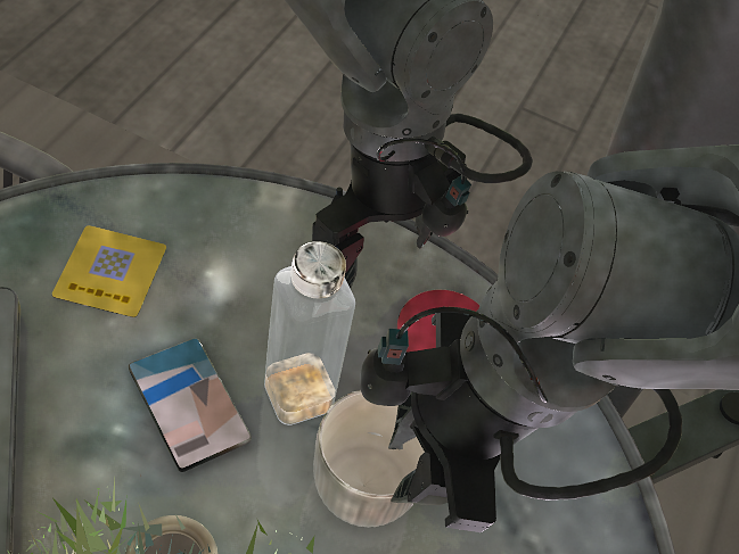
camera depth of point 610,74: 2279 millimetres
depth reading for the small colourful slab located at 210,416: 783 millimetres
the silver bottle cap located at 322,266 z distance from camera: 658 millimetres
